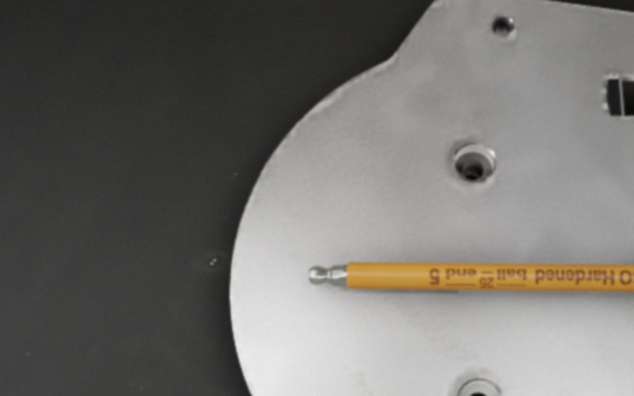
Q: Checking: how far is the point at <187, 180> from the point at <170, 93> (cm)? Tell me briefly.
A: Around 3.3 centimeters, point to point.
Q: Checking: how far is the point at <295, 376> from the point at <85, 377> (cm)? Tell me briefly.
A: Around 7.2 centimeters, point to point.
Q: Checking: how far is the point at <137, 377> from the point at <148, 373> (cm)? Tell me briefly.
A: Around 0.4 centimeters, point to point.
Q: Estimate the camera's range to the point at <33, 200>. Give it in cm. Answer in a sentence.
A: The point at <33, 200> sits about 28.9 centimeters away.
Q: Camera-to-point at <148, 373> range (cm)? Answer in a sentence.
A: That's 26.6 centimeters.
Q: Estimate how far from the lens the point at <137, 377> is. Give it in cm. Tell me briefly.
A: 26.6 centimeters, roughly.
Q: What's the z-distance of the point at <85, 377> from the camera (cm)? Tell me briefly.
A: 26.8 centimeters or so.
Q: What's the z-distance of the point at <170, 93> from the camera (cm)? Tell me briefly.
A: Roughly 29.6 centimeters.
